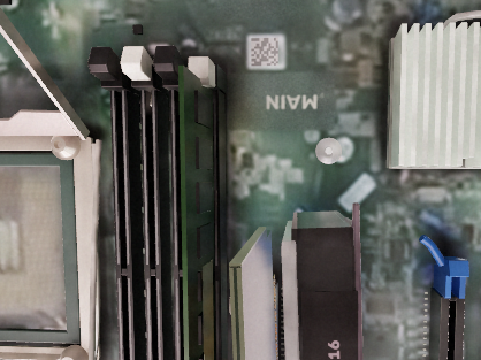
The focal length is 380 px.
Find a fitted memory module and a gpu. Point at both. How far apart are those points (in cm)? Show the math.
Fitted memory module: at (193, 273), depth ~ 10.7 cm
Gpu: at (308, 290), depth ~ 5.3 cm
Offset across the image ~ 3.1 cm
Depth offset = 10.7 - 5.3 = 5.4 cm
Straight-line distance = sqrt(offset across the image**2 + depth offset**2) = sqrt(3.1**2 + 5.4**2) = 6.2 cm
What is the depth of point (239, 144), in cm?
13.1
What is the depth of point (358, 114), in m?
0.128
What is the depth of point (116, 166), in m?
0.125
